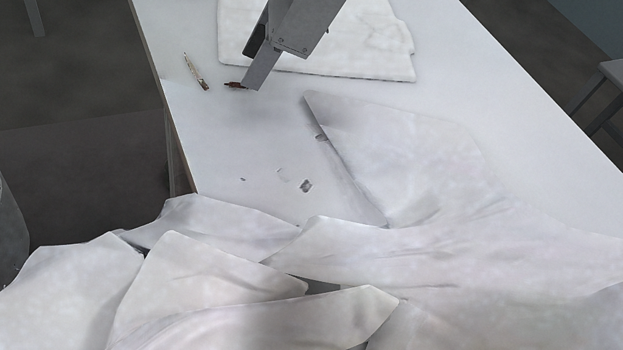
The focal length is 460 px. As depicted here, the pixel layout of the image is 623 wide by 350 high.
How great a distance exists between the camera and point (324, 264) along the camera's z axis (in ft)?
1.197

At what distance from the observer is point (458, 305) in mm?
294

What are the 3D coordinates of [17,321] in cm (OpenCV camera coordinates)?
(-20.4, 10.2, 31.9)

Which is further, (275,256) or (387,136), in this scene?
(387,136)

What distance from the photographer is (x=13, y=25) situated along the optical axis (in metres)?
1.600

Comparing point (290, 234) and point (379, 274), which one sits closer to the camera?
point (379, 274)

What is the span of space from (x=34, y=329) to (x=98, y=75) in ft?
4.621

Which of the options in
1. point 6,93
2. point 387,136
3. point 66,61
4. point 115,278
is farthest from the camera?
point 66,61

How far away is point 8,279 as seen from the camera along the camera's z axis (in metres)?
0.980

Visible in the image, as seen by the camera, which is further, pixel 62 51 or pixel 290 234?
pixel 62 51

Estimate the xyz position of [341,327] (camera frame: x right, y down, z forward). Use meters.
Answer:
(0.017, 0.089, 0.267)

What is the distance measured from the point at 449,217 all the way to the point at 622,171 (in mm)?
1795

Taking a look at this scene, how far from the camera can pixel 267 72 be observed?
548mm

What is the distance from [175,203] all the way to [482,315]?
34.4cm

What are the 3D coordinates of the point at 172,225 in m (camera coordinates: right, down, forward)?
(-0.133, 0.049, 0.440)

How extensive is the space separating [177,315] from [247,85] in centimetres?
35.5

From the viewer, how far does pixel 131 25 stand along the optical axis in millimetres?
1734

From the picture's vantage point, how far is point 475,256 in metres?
0.339

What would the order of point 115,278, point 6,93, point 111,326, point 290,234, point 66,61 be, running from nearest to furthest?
point 111,326 < point 115,278 < point 290,234 < point 6,93 < point 66,61

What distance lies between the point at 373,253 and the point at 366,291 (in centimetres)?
9.0

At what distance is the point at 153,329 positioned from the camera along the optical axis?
0.261m

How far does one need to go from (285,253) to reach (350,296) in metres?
0.113

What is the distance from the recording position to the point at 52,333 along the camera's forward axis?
1.042 ft
